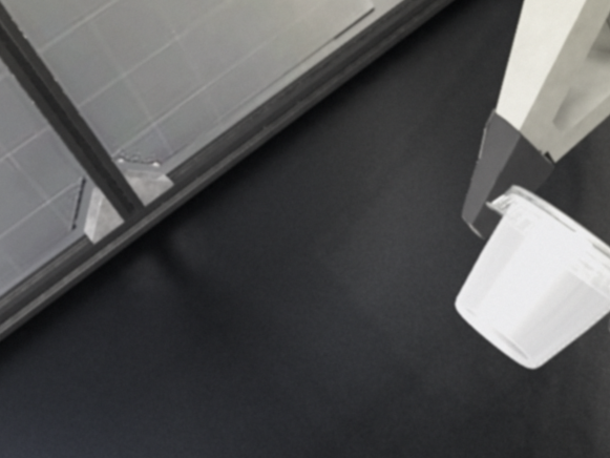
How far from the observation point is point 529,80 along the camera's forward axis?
192mm

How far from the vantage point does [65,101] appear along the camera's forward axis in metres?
0.463

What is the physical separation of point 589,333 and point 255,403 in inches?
7.52

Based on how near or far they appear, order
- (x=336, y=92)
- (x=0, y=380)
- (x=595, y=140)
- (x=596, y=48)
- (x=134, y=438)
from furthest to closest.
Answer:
(x=336, y=92) → (x=0, y=380) → (x=595, y=140) → (x=134, y=438) → (x=596, y=48)

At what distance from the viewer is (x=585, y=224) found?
41.6 cm

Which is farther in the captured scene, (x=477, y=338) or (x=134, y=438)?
(x=134, y=438)

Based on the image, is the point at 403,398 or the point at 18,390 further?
the point at 18,390

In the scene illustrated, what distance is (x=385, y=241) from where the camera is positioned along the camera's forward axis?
0.460 metres

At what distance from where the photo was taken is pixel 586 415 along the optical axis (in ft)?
1.116

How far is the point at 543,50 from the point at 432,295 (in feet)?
0.805

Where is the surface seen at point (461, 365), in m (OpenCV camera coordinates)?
(0.086, 0.075, 0.381)

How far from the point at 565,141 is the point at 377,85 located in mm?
384

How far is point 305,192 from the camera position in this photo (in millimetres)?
519

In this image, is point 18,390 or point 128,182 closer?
point 18,390

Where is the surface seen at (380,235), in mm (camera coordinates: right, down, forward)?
(51, 5, 464)

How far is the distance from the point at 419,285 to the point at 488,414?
0.315 feet

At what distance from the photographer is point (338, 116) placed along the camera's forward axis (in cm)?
56.8

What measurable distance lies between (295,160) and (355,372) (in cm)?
20.6

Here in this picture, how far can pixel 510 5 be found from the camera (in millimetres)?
592

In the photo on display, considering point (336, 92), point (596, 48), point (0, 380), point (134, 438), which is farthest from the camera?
point (336, 92)

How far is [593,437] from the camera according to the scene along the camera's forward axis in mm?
332

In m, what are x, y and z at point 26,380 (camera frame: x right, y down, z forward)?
(-0.195, 0.106, 0.482)

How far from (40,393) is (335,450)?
221mm
